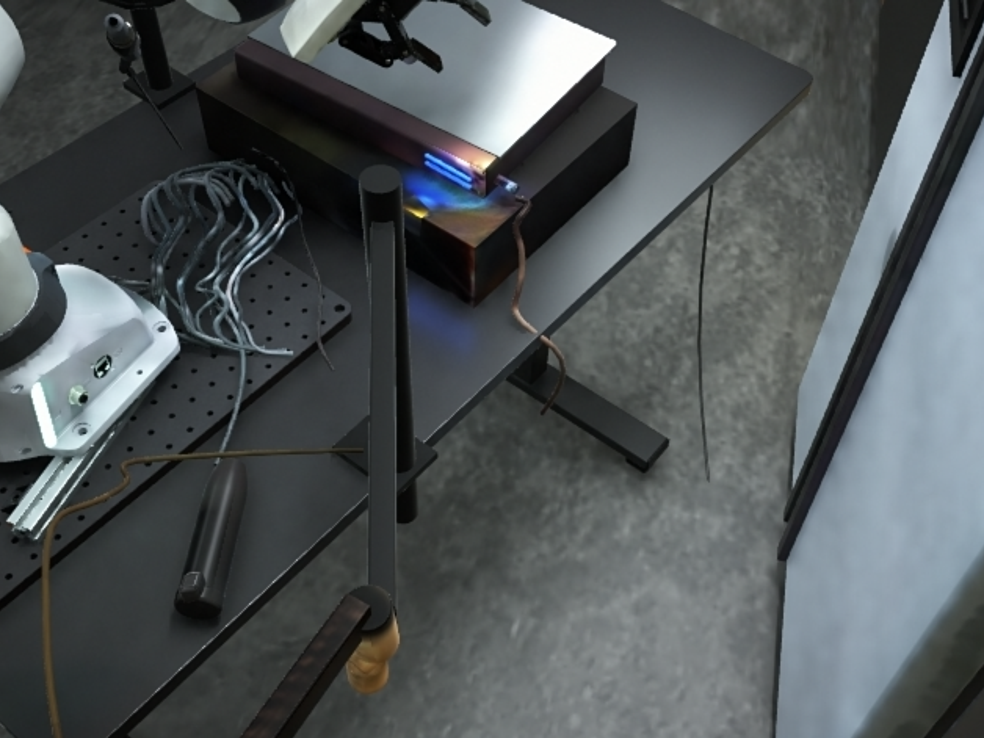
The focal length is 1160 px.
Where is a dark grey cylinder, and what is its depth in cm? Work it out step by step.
Pixel: (202, 558)
Edges: (192, 533), (236, 544)
Span in pixels = sqrt((236 - 192)^2 + (544 - 533)^2) = 45 px
Real span: about 3.8 cm
Depth = focal length * real span / span in pixels = 1160 * 3.8 / 45 = 98.0 cm
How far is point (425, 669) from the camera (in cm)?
182.8
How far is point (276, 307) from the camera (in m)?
1.204
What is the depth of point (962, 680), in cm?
108.8
